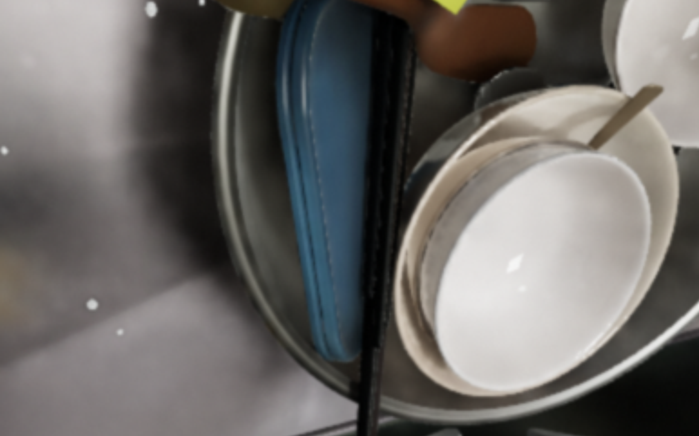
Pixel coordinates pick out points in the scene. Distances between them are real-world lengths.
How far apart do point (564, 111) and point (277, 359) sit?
175 millimetres

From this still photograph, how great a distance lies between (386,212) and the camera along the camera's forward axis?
0.338 metres

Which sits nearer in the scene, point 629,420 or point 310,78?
point 310,78

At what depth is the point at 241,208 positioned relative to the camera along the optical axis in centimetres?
29.8

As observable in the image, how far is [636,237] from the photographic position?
390 millimetres

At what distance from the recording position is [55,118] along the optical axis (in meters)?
0.330

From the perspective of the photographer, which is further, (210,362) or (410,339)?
(210,362)

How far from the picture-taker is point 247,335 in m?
0.408

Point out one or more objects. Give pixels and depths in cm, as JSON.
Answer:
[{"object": "black chopstick", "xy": [392, 136], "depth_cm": 33.6}, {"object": "reddish brown spoon", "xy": [466, 55], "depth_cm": 37.4}, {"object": "white bowl", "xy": [544, 227], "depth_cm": 41.4}]

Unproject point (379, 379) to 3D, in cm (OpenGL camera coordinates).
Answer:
(1.2, -6.4, -35.4)

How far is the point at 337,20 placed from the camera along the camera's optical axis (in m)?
0.299

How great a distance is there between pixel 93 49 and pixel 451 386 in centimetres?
20.1

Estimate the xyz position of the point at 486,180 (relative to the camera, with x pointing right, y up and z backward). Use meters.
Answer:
(0.054, 0.015, -0.347)

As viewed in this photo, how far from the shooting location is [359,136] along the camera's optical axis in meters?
0.333

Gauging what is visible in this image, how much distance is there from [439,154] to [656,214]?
12.8 cm

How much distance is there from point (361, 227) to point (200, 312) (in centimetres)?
9.3

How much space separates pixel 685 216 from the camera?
450 mm

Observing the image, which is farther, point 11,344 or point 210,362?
point 210,362
